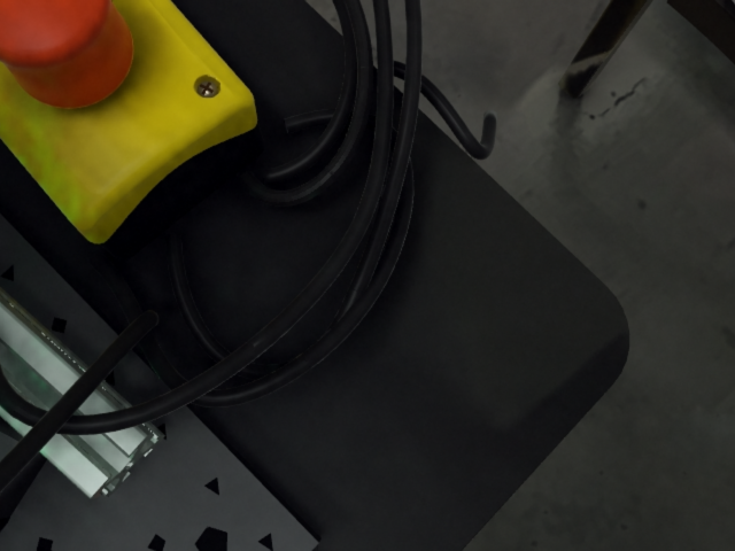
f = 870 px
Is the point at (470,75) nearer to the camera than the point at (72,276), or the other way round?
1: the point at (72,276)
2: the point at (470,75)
1
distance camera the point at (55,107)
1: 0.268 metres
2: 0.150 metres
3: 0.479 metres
1
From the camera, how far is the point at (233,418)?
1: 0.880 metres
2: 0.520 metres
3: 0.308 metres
3
